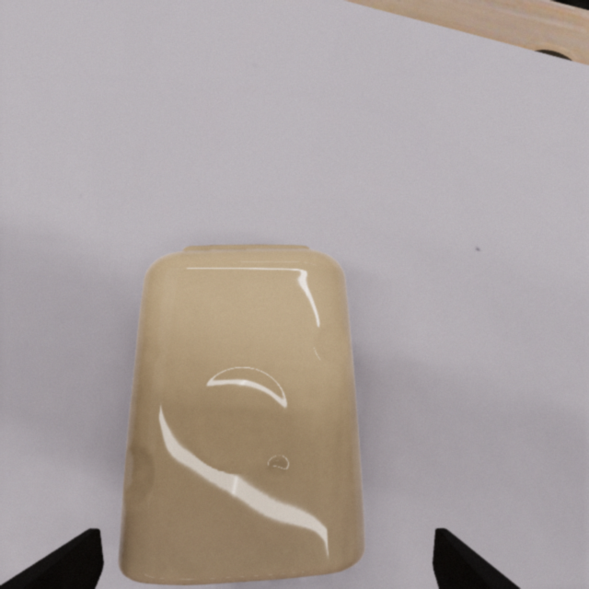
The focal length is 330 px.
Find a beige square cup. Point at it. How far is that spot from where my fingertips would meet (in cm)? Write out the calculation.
Where the fingertips would meet: pixel (268, 546), depth ≈ 9.8 cm
Beige square cup: pixel (277, 401), depth ≈ 10.7 cm
Ahead = object depth - fingertip depth = 10.7 - 9.8 = 0.9 cm
Right of the fingertips ≈ 0.2 cm
Down from the fingertips ≈ -4.0 cm
Total distance = √(ahead² + right² + down²) = √(0.9² + 0.2² + (-4.0)²) = 4.1 cm
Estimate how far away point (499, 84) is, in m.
0.247
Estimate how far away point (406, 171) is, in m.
0.227
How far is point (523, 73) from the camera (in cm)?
25.0
